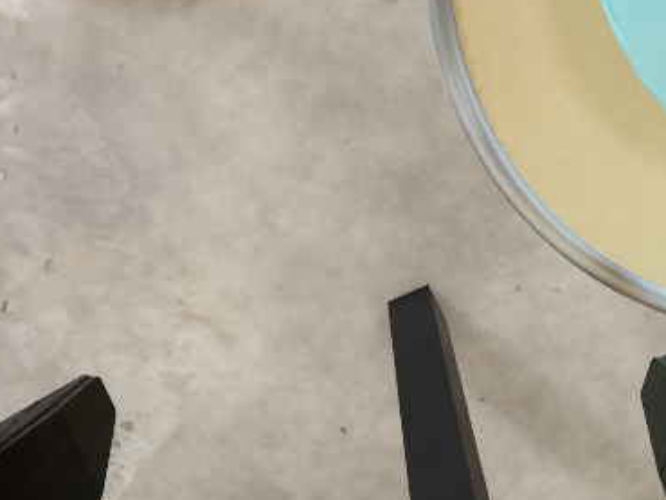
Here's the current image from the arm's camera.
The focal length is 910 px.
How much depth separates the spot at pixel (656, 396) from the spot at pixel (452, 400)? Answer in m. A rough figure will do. 0.68 m.
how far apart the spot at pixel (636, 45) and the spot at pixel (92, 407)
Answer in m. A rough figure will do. 0.26 m.
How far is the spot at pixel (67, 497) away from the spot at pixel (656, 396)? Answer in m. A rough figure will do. 0.09 m.
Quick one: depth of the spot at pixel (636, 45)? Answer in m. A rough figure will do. 0.33 m.
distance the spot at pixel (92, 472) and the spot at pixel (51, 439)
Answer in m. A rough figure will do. 0.02 m.
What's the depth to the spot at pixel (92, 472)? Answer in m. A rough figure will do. 0.14 m.
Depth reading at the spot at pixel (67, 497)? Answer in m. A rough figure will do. 0.13 m.
